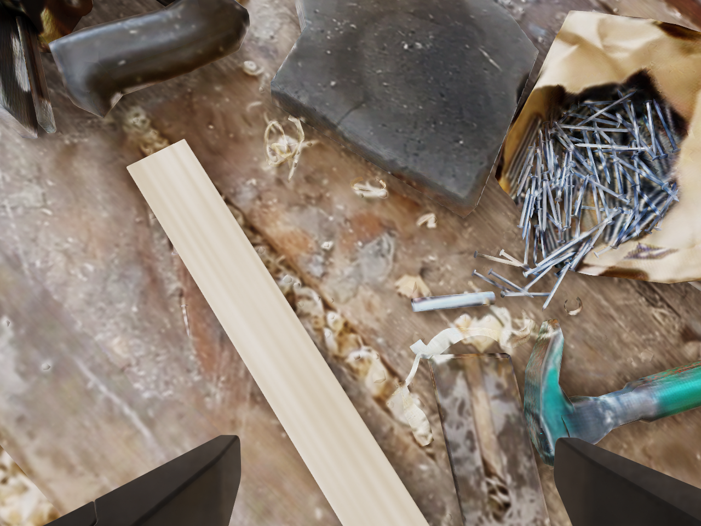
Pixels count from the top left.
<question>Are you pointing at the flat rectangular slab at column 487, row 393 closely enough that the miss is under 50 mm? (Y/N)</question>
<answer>N</answer>
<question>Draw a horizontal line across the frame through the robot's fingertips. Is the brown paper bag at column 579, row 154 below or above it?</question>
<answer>above</answer>
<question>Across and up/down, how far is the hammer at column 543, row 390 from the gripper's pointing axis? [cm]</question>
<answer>right by 9 cm, then down by 4 cm</answer>
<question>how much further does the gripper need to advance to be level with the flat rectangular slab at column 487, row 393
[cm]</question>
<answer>~15 cm</answer>
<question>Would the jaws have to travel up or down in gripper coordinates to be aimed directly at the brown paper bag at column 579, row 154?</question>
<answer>up</answer>
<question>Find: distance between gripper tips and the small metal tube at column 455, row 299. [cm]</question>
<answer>~17 cm</answer>
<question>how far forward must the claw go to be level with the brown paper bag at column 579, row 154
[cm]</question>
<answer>~20 cm</answer>
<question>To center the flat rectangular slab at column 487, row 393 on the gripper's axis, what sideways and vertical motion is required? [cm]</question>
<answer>right by 6 cm, then down by 5 cm</answer>
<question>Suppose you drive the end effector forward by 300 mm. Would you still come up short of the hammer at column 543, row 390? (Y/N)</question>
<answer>N</answer>
